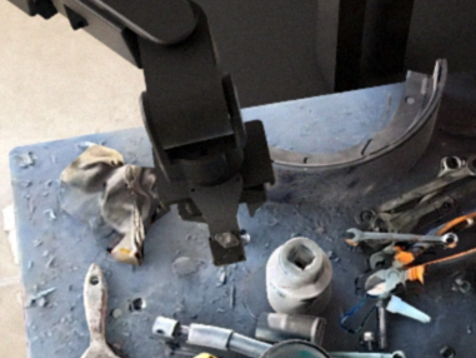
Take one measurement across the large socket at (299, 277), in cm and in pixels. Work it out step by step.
True size ≈ 6.3 cm
Edges: (266, 277), (332, 277)
Size in the image = 332 - 266 = 66 px
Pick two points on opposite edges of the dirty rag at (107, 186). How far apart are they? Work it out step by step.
True size ≈ 10.9 cm
Edges: (78, 157), (149, 228)
Size in the image = √((149 - 78)² + (228 - 157)²) = 100 px
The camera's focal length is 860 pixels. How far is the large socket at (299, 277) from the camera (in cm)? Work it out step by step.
Depth = focal length × true size / size in the image = 860 × 6.3 / 66 = 82.1 cm
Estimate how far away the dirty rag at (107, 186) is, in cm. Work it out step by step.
Depth = focal length × true size / size in the image = 860 × 10.9 / 100 = 93.7 cm
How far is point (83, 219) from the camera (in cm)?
89.0
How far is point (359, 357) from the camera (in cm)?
83.2
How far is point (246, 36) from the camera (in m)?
1.66
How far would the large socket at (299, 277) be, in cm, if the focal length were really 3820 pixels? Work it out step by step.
Depth = focal length × true size / size in the image = 3820 × 6.3 / 66 = 364.6 cm
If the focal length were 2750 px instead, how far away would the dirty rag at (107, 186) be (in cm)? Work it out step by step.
Depth = focal length × true size / size in the image = 2750 × 10.9 / 100 = 299.8 cm
